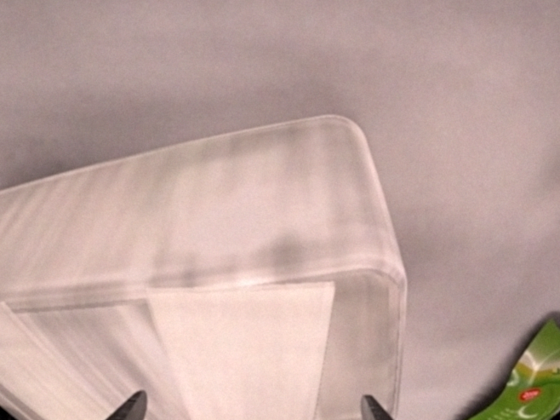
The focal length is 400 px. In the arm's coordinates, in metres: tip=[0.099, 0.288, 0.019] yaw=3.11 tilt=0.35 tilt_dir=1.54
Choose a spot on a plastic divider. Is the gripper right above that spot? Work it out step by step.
Plastic divider: pixel (259, 365)
Going straight down, the gripper lands at: (254, 367)
Offset right in the image ≈ 0.002 m
Offset up in the image ≈ 0.002 m
Image right, in the arm's axes = (cos(yaw), sin(yaw)) = (cos(3.11), sin(3.11)) = (-1.000, 0.032)
Image up, in the arm's axes = (-sin(yaw), cos(yaw)) = (-0.032, -1.000)
Move = offset right × image right + offset up × image up = 0.002 × (-1.000, 0.032) + 0.002 × (-0.032, -1.000) = (-0.002, -0.002) m
Target = tip + move = (0.099, 0.288) + (-0.002, -0.002) = (0.097, 0.286) m
Length of the move = √((-0.002)² + (-0.002)²) = 0.003 m
Lined up (within 0.02 m)? 0.003 < 0.02, so yes
